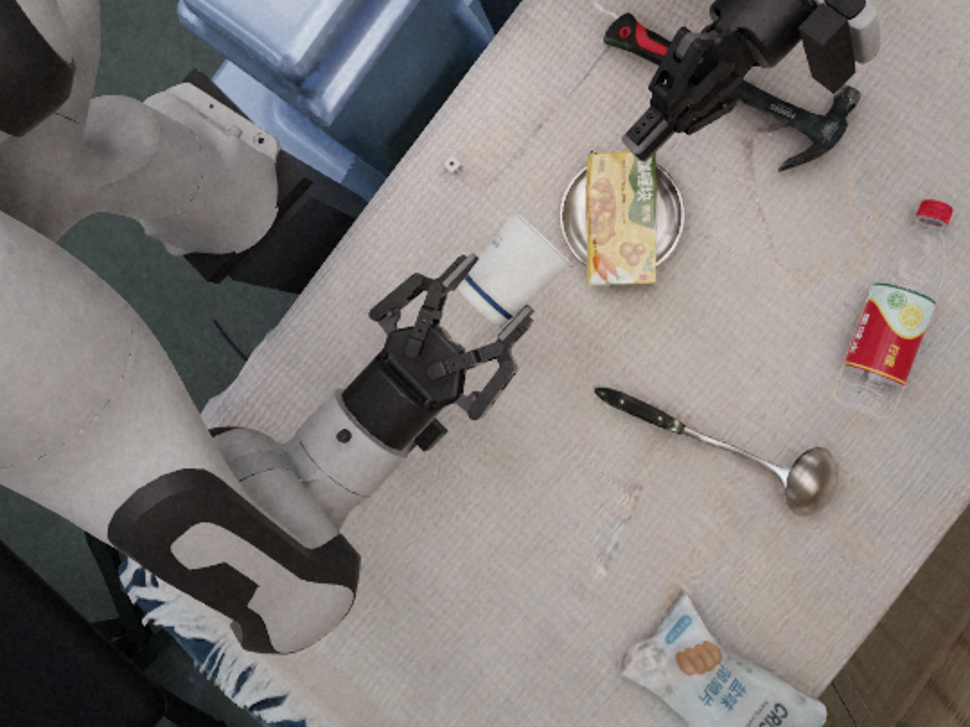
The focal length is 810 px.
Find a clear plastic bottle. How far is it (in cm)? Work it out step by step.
Pixel: (899, 300)
Edge pixels: (860, 410), (932, 217)
Size in the image = sqrt((932 - 860)^2 + (410 - 217)^2) = 206 px
Physical size: about 21.2 cm
Depth = focal length * physical size / size in the image = 810 * 21.2 / 206 = 83.4 cm
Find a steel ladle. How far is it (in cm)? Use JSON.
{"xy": [802, 487], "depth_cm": 81.9}
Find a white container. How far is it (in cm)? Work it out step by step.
Pixel: (500, 293)
Edge pixels: (474, 306), (544, 237)
Size in the image = sqrt((544 - 474)^2 + (306 - 237)^2) = 98 px
Physical size: about 8.3 cm
Depth = focal length * physical size / size in the image = 810 * 8.3 / 98 = 68.6 cm
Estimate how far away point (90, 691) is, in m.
1.27
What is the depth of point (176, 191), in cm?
79.6
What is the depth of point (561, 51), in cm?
94.4
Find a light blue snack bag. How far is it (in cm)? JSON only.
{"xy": [714, 691], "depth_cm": 83.4}
